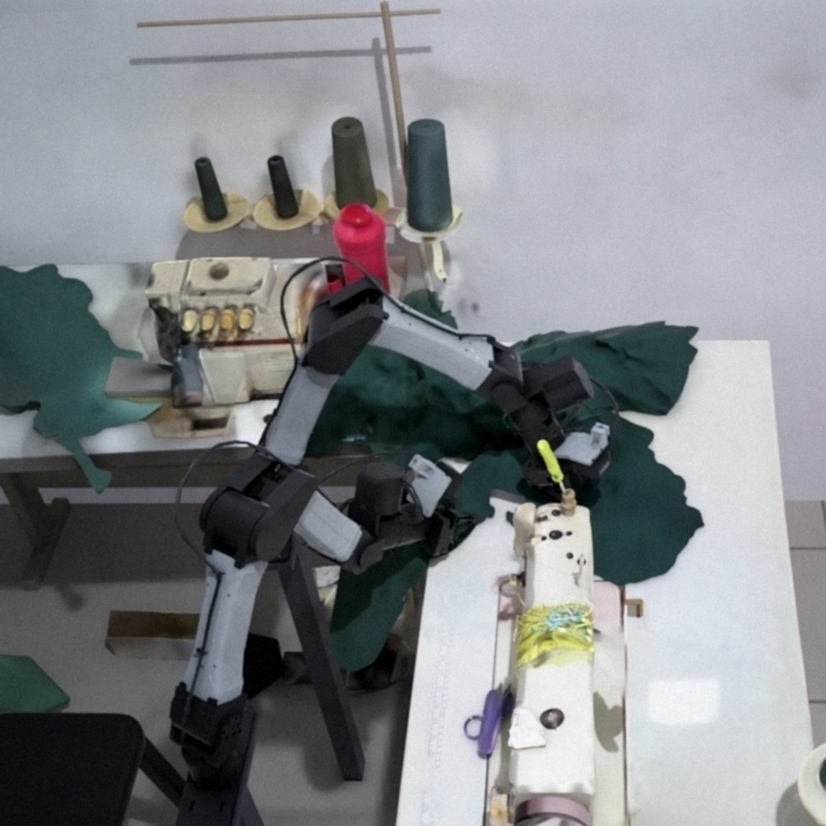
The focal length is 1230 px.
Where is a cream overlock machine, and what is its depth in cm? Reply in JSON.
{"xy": [228, 315], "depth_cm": 202.3}
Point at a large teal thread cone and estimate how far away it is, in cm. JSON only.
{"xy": [432, 211], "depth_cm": 215.9}
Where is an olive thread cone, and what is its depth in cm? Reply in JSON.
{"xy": [343, 130], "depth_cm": 212.1}
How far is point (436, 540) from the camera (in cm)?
181.1
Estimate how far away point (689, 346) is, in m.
2.117
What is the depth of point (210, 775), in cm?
158.0
